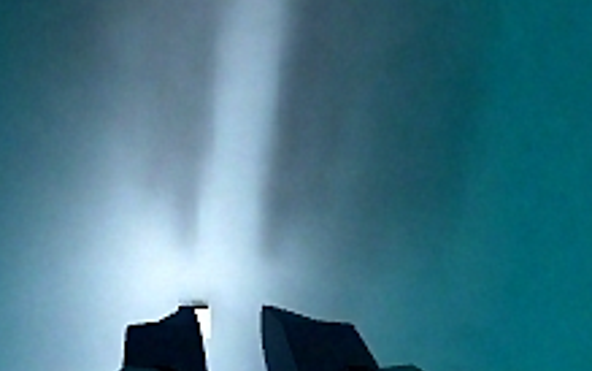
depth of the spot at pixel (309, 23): 205 mm
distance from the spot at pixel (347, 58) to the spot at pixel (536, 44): 40 mm
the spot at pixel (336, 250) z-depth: 216 mm
